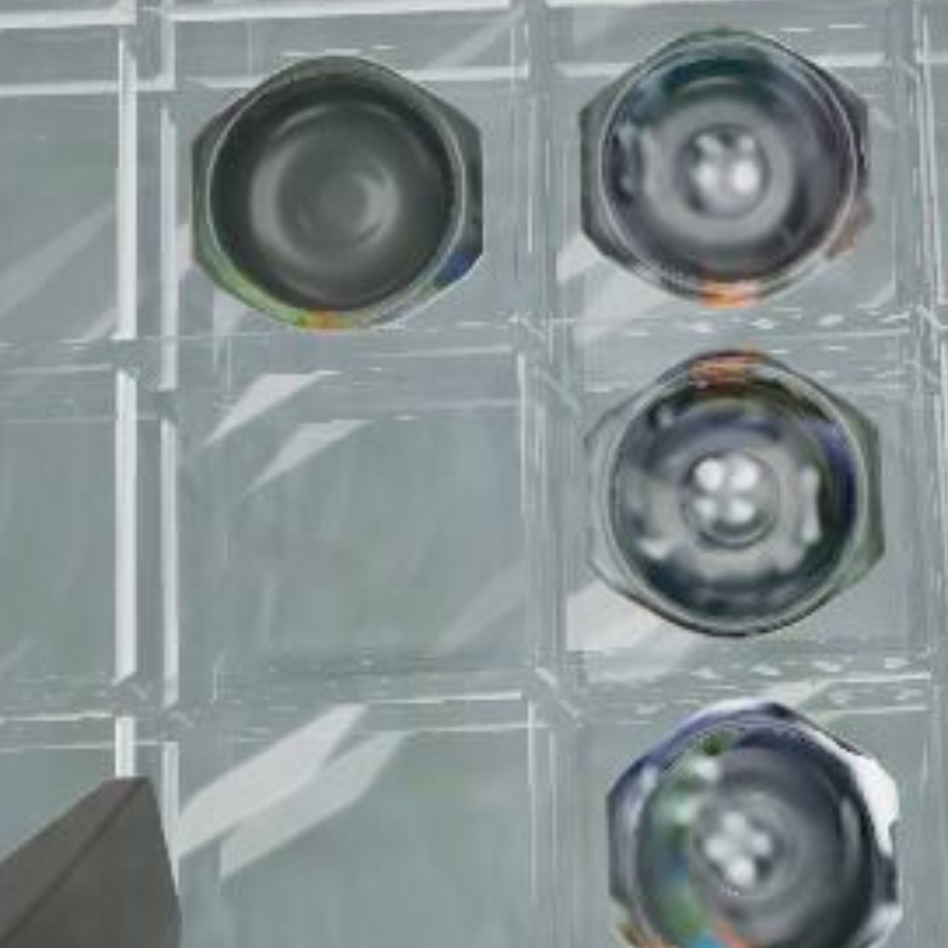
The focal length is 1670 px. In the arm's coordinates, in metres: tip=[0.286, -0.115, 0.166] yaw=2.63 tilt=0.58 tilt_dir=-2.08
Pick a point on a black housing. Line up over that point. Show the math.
Black housing: at (739, 173)
Spot straight below the gripper: (660, 626)
Gap right in the picture ≈ 0.018 m
Gap up in the picture ≈ 0.081 m
Picture right, in the arm's axes = (cos(yaw), sin(yaw)) = (cos(2.63), sin(2.63)) = (-0.872, 0.490)
Picture up, in the arm's axes = (-sin(yaw), cos(yaw)) = (-0.490, -0.872)
Move = gap right * picture right + gap up * picture up = 0.018 * (-0.872, 0.490) + 0.081 * (-0.490, -0.872) = (-0.055, -0.062) m
Goal = tip + move = (0.286, -0.115) + (-0.055, -0.062) = (0.231, -0.177) m
Length of the move = sqrt((-0.055)^2 + (-0.062)^2) = 0.083 m
Lined up before the move (within 0.02 m)? 0.083 >= 0.02, so no
